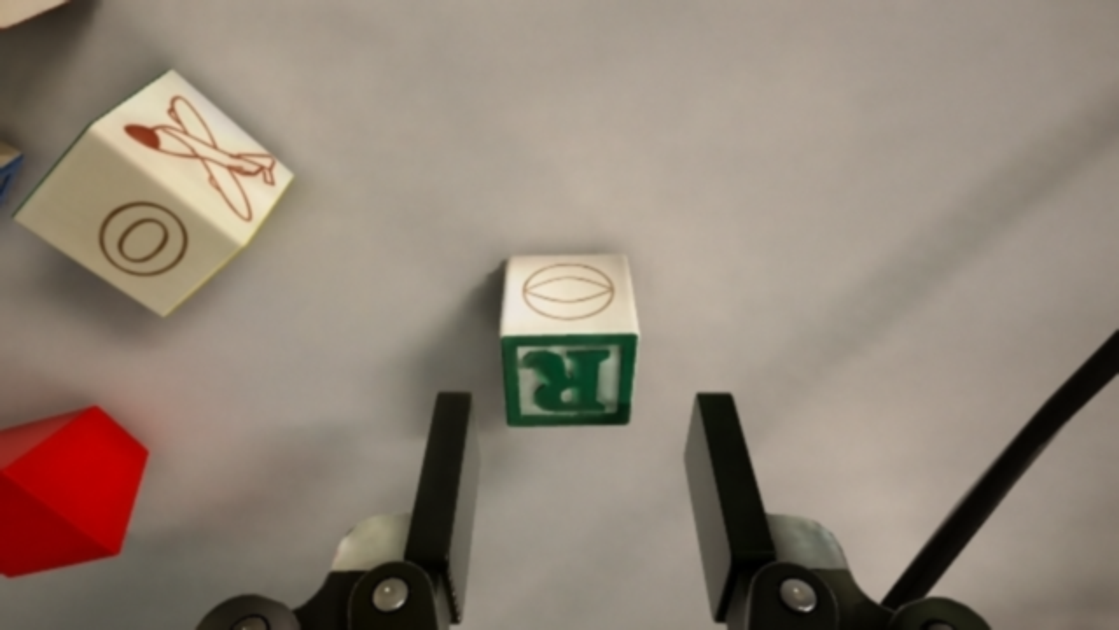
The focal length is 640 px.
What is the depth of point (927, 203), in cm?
15.3
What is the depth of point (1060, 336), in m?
0.180
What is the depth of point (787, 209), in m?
0.153
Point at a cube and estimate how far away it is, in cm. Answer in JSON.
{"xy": [569, 326], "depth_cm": 13.8}
